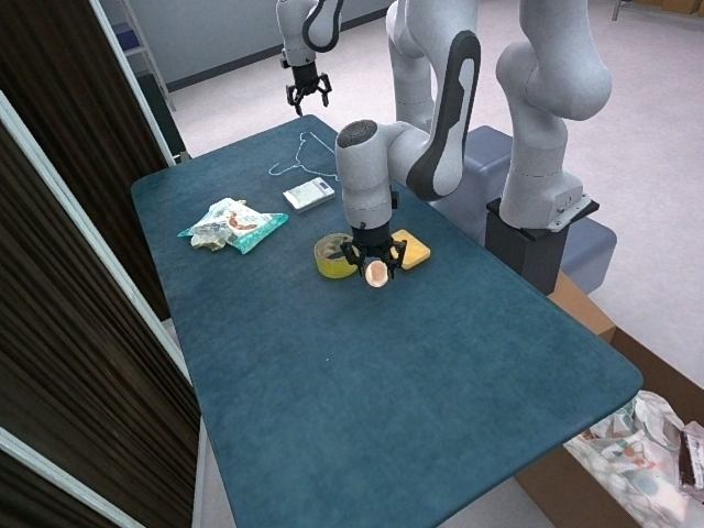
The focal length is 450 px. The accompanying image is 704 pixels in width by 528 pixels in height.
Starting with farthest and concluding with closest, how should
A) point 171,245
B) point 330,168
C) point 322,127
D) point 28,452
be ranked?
point 322,127
point 330,168
point 171,245
point 28,452

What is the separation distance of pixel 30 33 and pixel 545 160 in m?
1.379

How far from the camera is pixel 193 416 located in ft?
5.060

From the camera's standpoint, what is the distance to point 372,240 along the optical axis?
852 millimetres

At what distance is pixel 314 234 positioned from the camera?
1.193m

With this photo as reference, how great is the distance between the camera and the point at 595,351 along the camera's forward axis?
82.7cm

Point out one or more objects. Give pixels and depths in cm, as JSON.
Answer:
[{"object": "plastic food bag", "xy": [217, 242], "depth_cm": 120.9}, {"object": "digital kitchen scale", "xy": [309, 194], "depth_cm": 130.0}]

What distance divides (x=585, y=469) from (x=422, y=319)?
50.0cm

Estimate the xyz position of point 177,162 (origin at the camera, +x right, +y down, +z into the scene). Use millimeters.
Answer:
(-869, -507, 2243)

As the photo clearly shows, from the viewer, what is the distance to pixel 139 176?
1.581 metres

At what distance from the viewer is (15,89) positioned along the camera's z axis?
50.45 inches

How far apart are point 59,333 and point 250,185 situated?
680 mm

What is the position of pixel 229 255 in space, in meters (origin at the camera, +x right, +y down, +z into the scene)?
(-0.322, -0.022, 1.182)

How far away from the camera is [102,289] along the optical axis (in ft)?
3.794

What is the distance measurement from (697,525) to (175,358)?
4.650 ft

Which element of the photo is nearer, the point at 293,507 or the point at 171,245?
the point at 293,507

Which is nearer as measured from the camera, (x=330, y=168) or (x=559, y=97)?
(x=559, y=97)

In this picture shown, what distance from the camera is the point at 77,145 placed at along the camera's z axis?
1.434m
